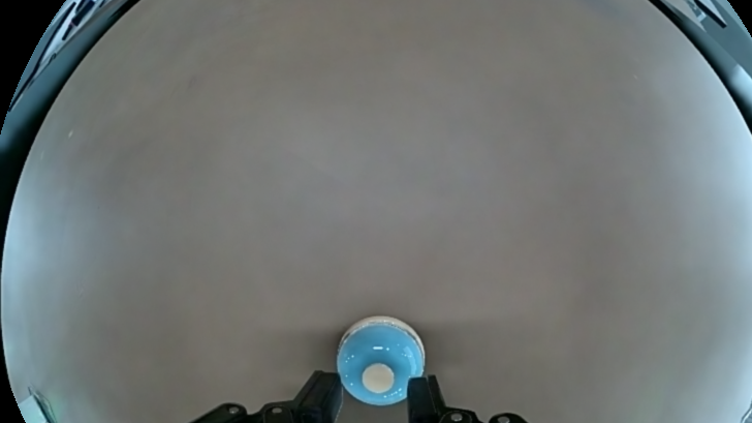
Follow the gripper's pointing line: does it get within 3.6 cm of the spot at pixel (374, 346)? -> Yes.
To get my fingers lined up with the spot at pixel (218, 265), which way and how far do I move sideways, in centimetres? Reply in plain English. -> I need to move sideways to line up with the spot at pixel (218, 265), and the move is 13.7 cm to the left.
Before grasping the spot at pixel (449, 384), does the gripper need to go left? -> No.
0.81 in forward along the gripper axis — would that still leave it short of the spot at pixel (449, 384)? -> Yes.
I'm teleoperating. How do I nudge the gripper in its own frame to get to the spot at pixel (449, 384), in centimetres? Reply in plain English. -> Using the gripper's own axes, the move from the fingertips to the spot at pixel (449, 384) is 5.5 cm to the right, 2.1 cm down and 4.6 cm forward.
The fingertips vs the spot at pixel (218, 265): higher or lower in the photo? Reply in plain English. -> The fingertips are lower in the photo.
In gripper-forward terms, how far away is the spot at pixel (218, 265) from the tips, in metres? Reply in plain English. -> To be level with the spot at pixel (218, 265), the gripper must still advance 0.046 m.
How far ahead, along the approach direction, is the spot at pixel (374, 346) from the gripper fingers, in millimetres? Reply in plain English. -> Depth-wise, along the approach, the spot at pixel (374, 346) lies in front of the fingers by 13 mm.
